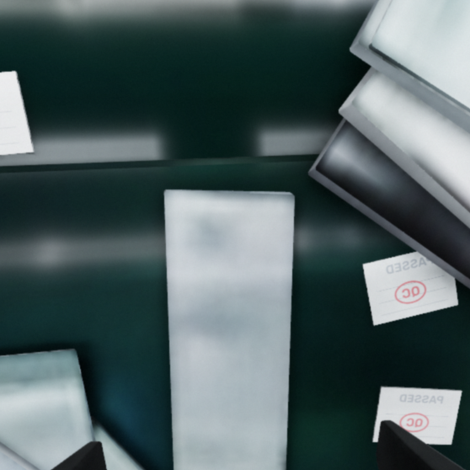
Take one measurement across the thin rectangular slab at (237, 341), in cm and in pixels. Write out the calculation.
Physical span ≈ 5.9 cm
Edge pixels: (169, 341), (289, 341)
Apparent span = 289 - 169 = 120 px
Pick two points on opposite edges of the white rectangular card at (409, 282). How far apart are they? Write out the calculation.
Physical span ≈ 3.3 cm
Edge pixels: (402, 254), (417, 314)
Apparent span = √((417 - 402)² + (314 - 254)²) = 62 px
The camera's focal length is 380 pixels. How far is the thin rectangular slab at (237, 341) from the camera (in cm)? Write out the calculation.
Depth = focal length · physical span / apparent span = 380 · 5.9 / 120 = 18.7 cm
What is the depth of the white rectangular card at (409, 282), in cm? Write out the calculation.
Depth = focal length · physical span / apparent span = 380 · 3.3 / 62 = 20.2 cm
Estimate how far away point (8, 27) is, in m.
0.16
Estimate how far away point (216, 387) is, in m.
0.20
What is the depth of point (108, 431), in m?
0.20
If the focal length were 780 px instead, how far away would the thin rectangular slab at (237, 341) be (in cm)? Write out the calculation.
Depth = focal length · physical span / apparent span = 780 · 5.9 / 120 = 38.4 cm
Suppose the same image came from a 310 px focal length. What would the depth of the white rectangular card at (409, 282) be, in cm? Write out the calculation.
Depth = focal length · physical span / apparent span = 310 · 3.3 / 62 = 16.5 cm
